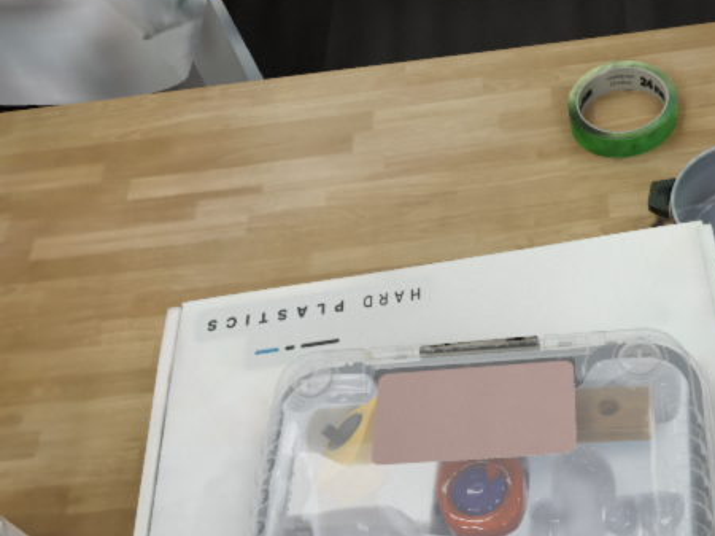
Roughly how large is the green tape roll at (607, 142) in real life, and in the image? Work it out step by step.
Real size ≈ 9.9 cm
Edges: (568, 108), (676, 108)
Apparent size = 676 - 568 = 108 px
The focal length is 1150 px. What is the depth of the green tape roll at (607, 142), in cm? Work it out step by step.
Distance = focal length × real size / apparent size = 1150 × 9.9 / 108 = 105.4 cm
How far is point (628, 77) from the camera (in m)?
1.10
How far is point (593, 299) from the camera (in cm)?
83.8
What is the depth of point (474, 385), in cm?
71.7
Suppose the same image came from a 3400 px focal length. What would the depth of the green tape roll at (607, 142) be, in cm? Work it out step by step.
Distance = focal length × real size / apparent size = 3400 × 9.9 / 108 = 311.7 cm
